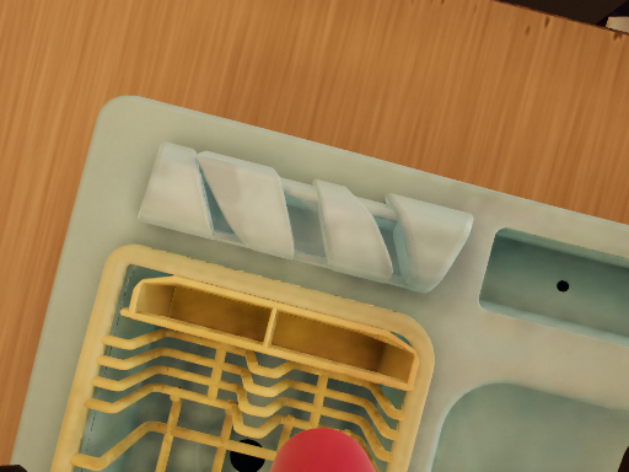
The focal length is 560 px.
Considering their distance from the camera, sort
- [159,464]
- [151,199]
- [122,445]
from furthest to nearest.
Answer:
[159,464]
[122,445]
[151,199]

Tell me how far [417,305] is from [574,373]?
67 mm

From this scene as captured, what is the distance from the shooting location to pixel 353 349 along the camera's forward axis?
253 mm

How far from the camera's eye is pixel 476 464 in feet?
0.915

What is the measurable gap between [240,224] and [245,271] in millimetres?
24

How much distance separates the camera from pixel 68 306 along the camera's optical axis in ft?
0.721

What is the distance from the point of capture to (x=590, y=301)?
0.256 metres

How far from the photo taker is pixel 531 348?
0.719 feet

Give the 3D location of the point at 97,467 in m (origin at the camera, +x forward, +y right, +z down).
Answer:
(0.215, -0.083, 0.089)

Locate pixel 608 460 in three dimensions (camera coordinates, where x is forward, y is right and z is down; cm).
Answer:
(27.9, 14.6, 11.1)

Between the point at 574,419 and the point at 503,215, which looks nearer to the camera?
the point at 503,215

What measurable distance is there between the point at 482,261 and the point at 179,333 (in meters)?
0.135

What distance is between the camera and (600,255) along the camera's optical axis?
229 millimetres

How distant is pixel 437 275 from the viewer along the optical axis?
20.2cm

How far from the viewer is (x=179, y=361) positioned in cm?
27.3

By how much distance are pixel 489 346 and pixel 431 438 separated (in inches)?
1.67
